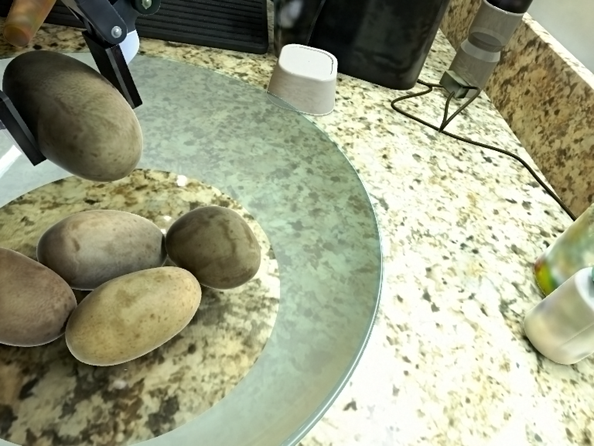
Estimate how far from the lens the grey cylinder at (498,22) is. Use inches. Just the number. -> 20
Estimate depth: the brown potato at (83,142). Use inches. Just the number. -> 7
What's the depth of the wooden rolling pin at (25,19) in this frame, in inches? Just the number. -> 16
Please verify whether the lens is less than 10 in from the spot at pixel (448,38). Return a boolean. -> False
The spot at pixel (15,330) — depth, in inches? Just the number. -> 8
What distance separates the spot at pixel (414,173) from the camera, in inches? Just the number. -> 17
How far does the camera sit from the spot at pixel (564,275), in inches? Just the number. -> 13
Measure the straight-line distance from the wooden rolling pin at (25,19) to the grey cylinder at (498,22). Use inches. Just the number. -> 21
